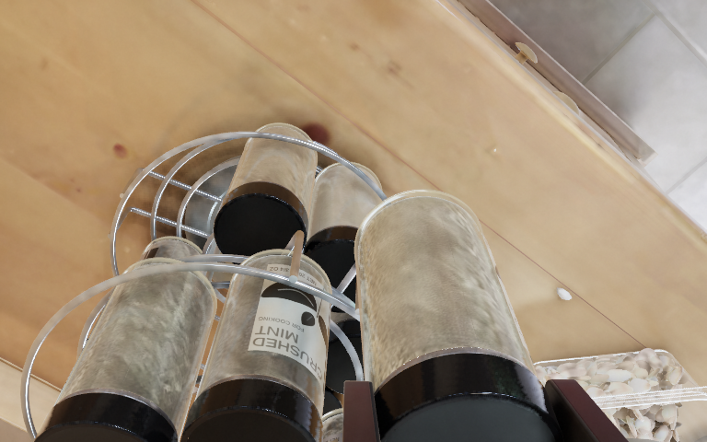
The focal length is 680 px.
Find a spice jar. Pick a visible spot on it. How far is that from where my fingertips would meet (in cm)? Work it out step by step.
Where the fingertips would meet: pixel (455, 412), depth ~ 16.7 cm
Spice jar: pixel (412, 284), depth ~ 17.6 cm
Ahead = object depth - fingertip depth = 17.6 - 16.7 = 0.9 cm
Right of the fingertips ~ -1.0 cm
Down from the fingertips ~ -3.1 cm
Straight-line distance = sqrt(ahead**2 + right**2 + down**2) = sqrt(0.9**2 + (-1.0)**2 + (-3.1)**2) = 3.4 cm
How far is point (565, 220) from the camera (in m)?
0.44
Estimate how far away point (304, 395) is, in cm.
21.5
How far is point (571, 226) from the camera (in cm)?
43.9
